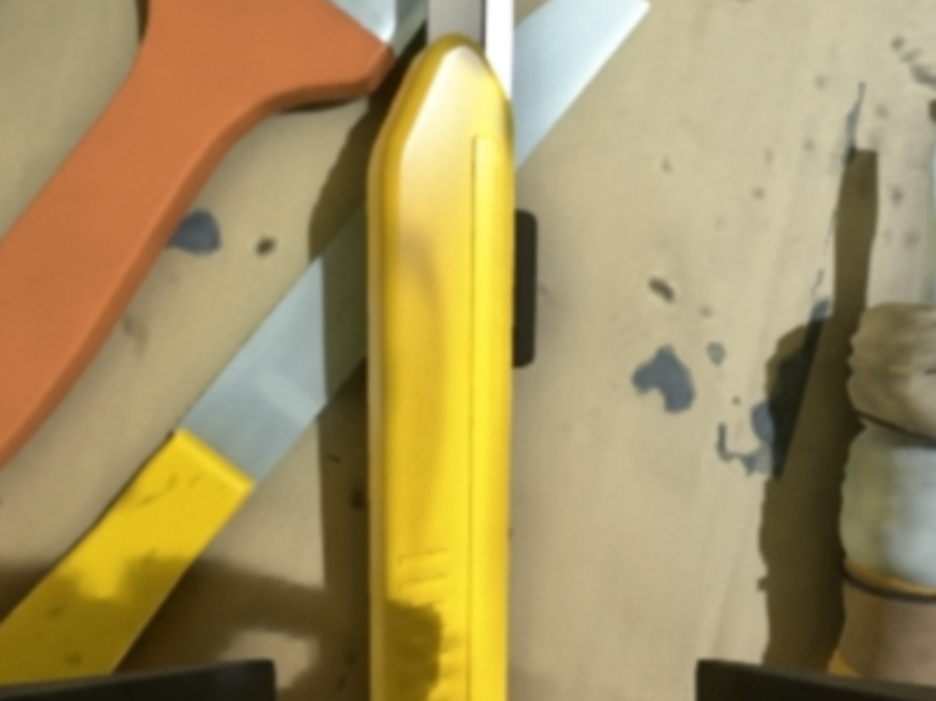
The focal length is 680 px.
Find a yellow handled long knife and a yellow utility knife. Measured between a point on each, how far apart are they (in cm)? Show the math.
Yellow handled long knife: at (172, 491), depth ≈ 13.5 cm
Yellow utility knife: at (458, 423), depth ≈ 12.6 cm
Difference across the image ≈ 6.0 cm
Depth difference = 13.5 - 12.6 = 0.9 cm
Distance = sqrt(difference across the image^2 + depth difference^2) = sqrt(6.0^2 + 0.9^2) = 6.1 cm
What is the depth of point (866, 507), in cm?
13.1
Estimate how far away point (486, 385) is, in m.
0.126
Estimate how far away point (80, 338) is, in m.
0.134
